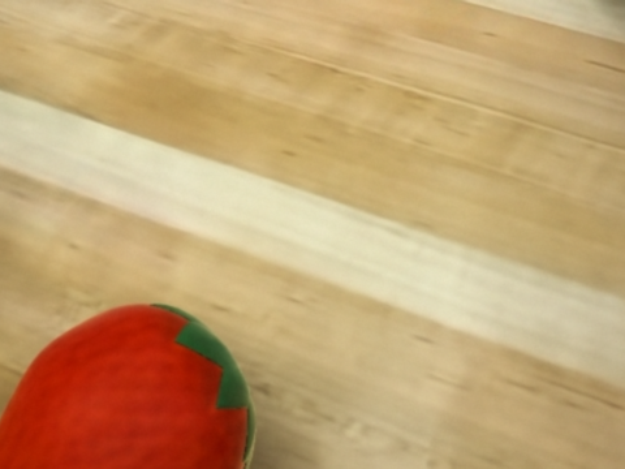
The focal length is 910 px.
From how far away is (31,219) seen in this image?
227 mm

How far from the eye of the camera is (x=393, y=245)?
229mm

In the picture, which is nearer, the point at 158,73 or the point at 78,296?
the point at 78,296

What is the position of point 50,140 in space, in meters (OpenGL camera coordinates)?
(-0.072, 0.026, -0.248)

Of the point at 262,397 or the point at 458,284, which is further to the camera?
the point at 458,284

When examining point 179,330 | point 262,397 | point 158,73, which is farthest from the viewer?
point 158,73

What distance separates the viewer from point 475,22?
296 mm

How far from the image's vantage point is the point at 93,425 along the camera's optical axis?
0.468 feet

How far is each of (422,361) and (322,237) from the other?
43 millimetres

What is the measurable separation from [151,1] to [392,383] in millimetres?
159

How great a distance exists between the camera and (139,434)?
14.3cm

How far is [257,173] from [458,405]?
8.4 centimetres

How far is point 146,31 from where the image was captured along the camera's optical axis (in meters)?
0.28

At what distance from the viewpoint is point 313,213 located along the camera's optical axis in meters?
0.23

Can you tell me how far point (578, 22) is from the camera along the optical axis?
299 mm

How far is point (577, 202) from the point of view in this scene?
243 millimetres

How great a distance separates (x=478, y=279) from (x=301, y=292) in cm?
4.3

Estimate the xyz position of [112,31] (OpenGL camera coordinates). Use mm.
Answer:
(-63, 63, -283)

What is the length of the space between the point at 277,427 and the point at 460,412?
0.04 metres

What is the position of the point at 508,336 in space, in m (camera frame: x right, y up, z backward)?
(0.045, -0.024, -0.212)

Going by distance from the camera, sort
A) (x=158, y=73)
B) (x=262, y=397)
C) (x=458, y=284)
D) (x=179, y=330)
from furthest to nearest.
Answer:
1. (x=158, y=73)
2. (x=458, y=284)
3. (x=262, y=397)
4. (x=179, y=330)

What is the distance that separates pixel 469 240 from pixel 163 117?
0.09 m

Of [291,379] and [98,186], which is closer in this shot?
[291,379]
